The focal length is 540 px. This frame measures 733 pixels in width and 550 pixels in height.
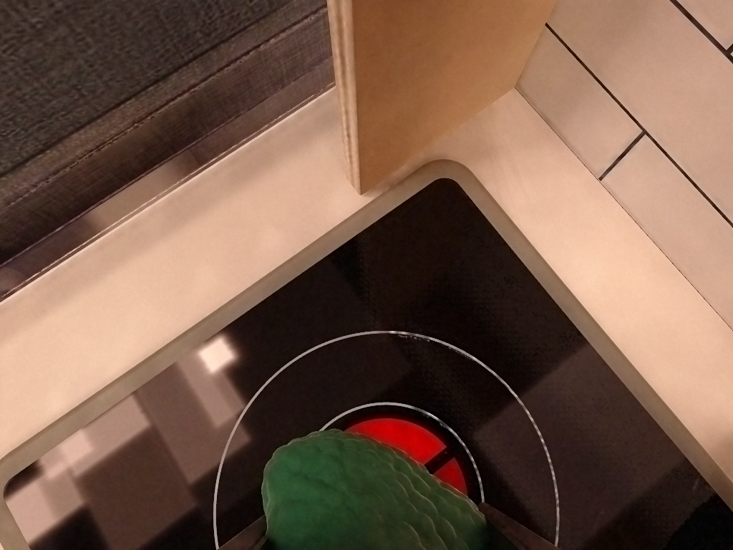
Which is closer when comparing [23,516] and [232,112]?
[23,516]

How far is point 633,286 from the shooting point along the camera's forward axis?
188 mm

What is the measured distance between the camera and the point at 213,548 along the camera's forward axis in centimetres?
16.5

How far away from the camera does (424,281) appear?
7.27 inches

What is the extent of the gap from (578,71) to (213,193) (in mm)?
131

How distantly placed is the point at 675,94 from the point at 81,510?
0.213 meters

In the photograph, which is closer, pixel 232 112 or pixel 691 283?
pixel 691 283

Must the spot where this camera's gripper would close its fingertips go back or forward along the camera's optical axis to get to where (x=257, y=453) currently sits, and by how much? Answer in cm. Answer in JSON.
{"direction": "forward", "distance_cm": 5.2}

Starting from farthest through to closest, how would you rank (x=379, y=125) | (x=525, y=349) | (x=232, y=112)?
(x=232, y=112), (x=525, y=349), (x=379, y=125)

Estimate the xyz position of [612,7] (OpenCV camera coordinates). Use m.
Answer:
(0.067, -0.073, 0.146)

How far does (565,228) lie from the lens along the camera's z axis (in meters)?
0.193

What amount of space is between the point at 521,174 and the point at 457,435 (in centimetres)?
9.6

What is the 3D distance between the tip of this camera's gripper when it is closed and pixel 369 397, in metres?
0.058

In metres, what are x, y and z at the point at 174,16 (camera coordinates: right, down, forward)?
(-0.085, -0.114, 0.238)

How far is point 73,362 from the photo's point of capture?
0.182 meters

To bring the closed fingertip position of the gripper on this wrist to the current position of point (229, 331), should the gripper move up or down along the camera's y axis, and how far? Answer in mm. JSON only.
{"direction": "up", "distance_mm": 35}

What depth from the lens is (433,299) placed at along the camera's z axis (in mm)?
183

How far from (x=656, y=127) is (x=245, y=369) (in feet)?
0.485

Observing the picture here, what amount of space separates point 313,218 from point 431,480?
0.112 meters

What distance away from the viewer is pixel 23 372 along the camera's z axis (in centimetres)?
18.2

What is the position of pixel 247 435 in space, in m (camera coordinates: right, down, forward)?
(-0.038, 0.052, 0.173)

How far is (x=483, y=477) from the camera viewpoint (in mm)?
170

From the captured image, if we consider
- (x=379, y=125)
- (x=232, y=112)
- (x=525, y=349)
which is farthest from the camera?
(x=232, y=112)

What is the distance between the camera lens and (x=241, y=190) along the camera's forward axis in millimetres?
197

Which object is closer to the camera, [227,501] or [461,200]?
[227,501]

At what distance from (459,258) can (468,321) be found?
0.022 meters

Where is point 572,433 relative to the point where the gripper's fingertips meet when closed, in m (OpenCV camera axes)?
(0.064, -0.003, 0.053)
